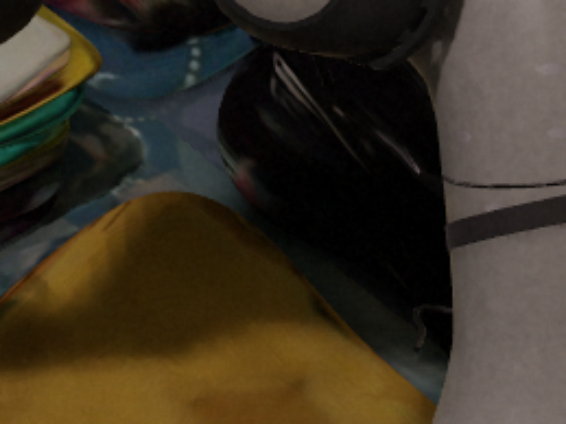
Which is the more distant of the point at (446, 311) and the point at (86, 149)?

point at (86, 149)

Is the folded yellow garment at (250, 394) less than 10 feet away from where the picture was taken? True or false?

true

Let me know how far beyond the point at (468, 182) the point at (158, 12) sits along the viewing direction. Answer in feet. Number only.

2.4

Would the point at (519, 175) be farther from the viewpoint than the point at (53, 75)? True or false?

false

